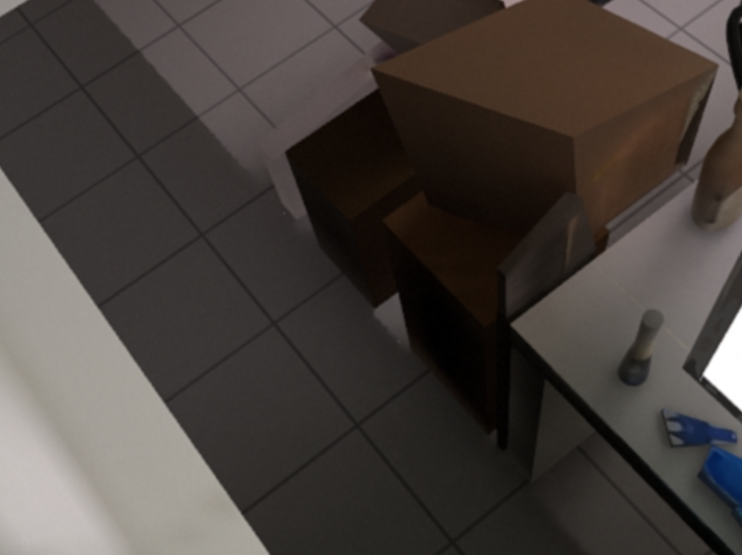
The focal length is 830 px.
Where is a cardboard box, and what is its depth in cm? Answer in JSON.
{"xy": [523, 91], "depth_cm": 128.0}
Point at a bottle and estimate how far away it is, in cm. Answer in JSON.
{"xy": [736, 150], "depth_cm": 129.7}
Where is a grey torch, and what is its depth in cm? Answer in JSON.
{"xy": [634, 358], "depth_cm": 128.9}
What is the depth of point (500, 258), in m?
1.632
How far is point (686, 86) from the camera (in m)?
1.309
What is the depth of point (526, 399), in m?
1.642
